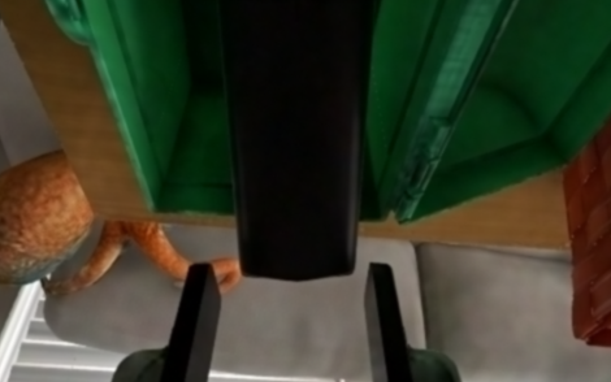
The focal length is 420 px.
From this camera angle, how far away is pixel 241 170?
4.44 inches

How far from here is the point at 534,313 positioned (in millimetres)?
1163

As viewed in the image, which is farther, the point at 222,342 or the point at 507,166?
the point at 222,342

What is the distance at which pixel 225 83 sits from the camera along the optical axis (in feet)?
0.348

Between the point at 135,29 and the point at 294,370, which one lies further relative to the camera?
the point at 294,370

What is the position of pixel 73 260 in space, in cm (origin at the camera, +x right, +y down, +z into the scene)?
(-51.7, 15.8, 93.0)

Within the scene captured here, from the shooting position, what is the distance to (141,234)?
0.757 meters

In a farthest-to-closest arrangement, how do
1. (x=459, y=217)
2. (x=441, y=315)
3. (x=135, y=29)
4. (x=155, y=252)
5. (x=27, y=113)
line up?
(x=441, y=315) > (x=27, y=113) > (x=155, y=252) > (x=459, y=217) > (x=135, y=29)

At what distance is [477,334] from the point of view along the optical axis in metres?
1.098

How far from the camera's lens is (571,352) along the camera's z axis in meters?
1.153

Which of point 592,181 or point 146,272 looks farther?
point 146,272

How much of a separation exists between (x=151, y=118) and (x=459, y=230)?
19.2 cm

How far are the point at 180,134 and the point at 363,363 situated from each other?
97.0cm

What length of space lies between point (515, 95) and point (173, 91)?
0.126 metres

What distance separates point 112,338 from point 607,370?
52.28 inches

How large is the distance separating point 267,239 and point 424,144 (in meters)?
0.050

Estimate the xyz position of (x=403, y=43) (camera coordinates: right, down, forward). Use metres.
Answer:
(0.026, -0.038, 0.113)

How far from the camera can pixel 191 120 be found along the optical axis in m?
0.151

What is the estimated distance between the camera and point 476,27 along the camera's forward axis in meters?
0.084

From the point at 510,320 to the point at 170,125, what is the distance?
1.228 metres

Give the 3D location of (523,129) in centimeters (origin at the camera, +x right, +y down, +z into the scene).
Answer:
(8.2, -2.3, 15.9)

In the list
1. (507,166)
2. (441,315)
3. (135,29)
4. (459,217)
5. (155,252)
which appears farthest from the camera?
(441,315)

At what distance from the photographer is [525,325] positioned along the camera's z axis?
114.1cm
